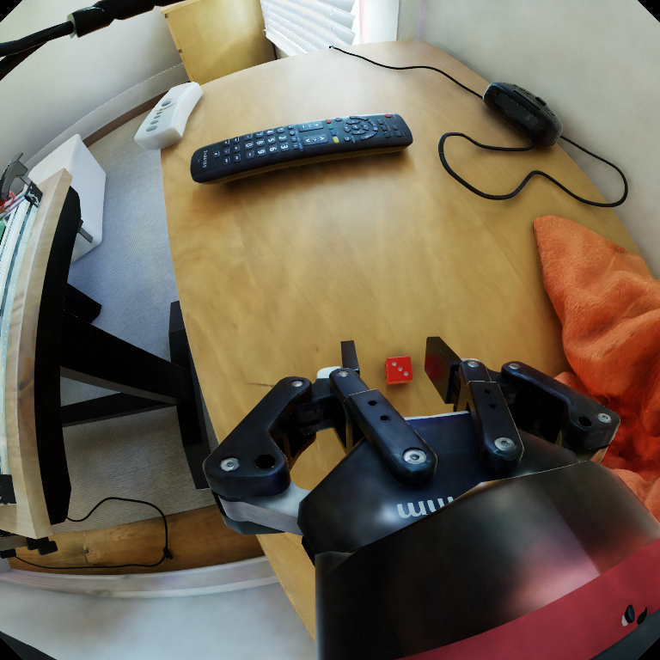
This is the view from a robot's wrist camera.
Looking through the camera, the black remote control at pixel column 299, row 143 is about 24.4 cm away.
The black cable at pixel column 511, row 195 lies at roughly 23.5 cm from the camera.
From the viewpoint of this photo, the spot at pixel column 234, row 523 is 7.7 cm away.
